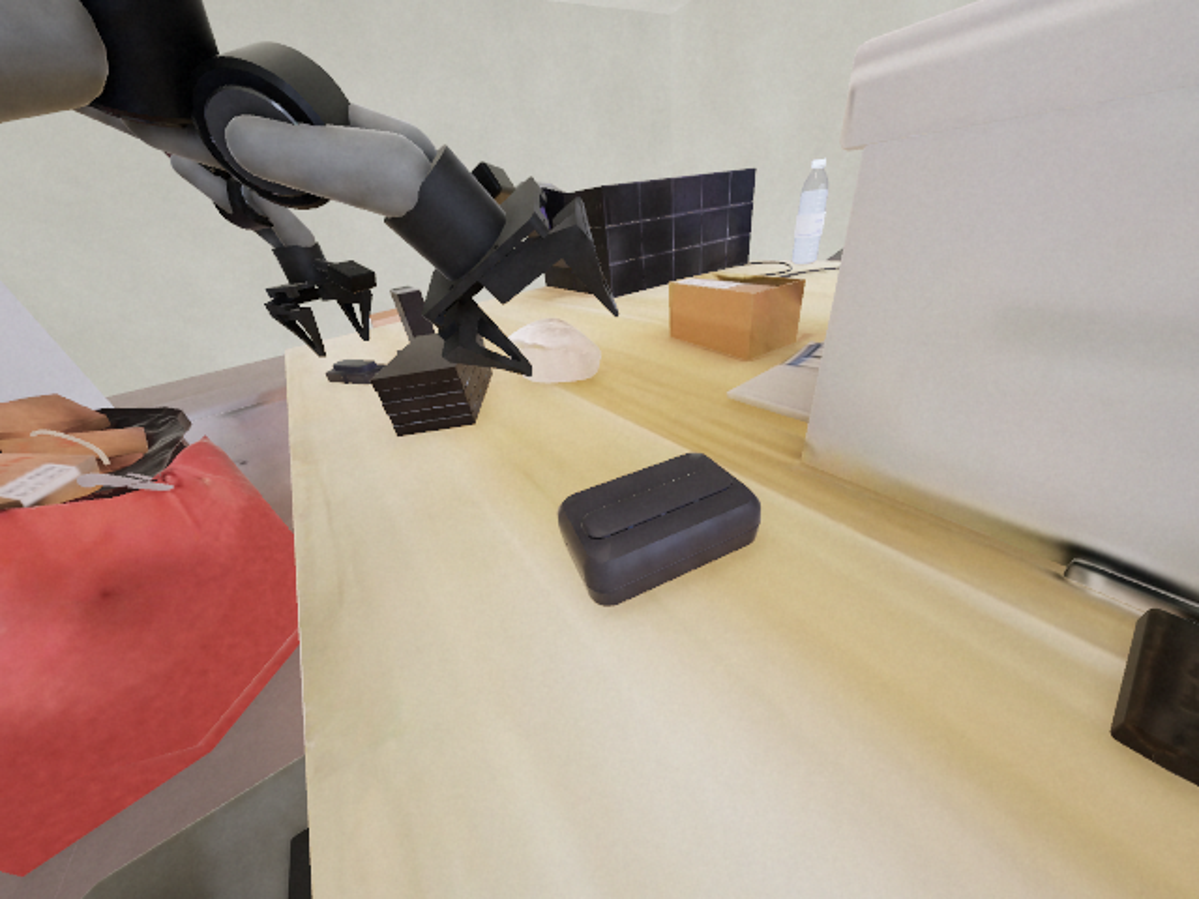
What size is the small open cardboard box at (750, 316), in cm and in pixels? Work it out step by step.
Actual size ≈ 18.3 cm
Edges: (668, 310), (799, 321)
Apparent size = √((799 - 668)² + (321 - 310)²) = 131 px
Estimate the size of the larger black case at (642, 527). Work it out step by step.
Actual size ≈ 11.3 cm
Edges: (572, 559), (741, 482)
Apparent size = √((741 - 572)² + (559 - 482)²) = 186 px
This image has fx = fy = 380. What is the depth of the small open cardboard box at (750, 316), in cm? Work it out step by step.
Distance from the camera = focal length × actual size / apparent size = 380 × 18.3 / 131 = 53.1 cm
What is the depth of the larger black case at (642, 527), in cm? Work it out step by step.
Distance from the camera = focal length × actual size / apparent size = 380 × 11.3 / 186 = 23.1 cm
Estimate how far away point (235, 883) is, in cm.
52.8
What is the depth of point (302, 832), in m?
0.560
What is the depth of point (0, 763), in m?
0.618
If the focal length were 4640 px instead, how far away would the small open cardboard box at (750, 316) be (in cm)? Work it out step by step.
Distance from the camera = focal length × actual size / apparent size = 4640 × 18.3 / 131 = 648.2 cm
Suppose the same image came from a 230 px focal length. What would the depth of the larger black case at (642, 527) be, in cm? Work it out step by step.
Distance from the camera = focal length × actual size / apparent size = 230 × 11.3 / 186 = 14.0 cm
